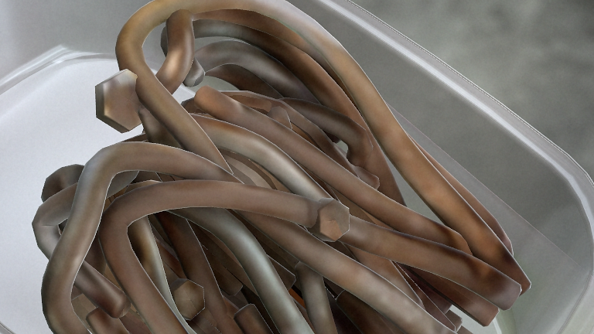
From where this photo was taken, how far away is the bent rusty bolt at (x=452, y=203)? Reply in plain English. The bent rusty bolt at (x=452, y=203) sits about 52.0cm away.
Please give distance of the point at (x=397, y=9) from the point at (x=469, y=34). Reply in plain English. Just about 8.4cm.
Is the point at (x=315, y=114) located more distant from the camera compared to the point at (x=469, y=34)? No
how far is the point at (x=509, y=293) from the bent rusty bolt at (x=452, y=203) in real life
Reply in plain English. Just about 2.9cm.
depth from camera for the point at (x=340, y=243)
Reply in plain English. Maybe 53.6cm.
Work out how far the point at (x=469, y=65) is from the camera's viewpoint. Reply in plain English. It's 206.6cm away.
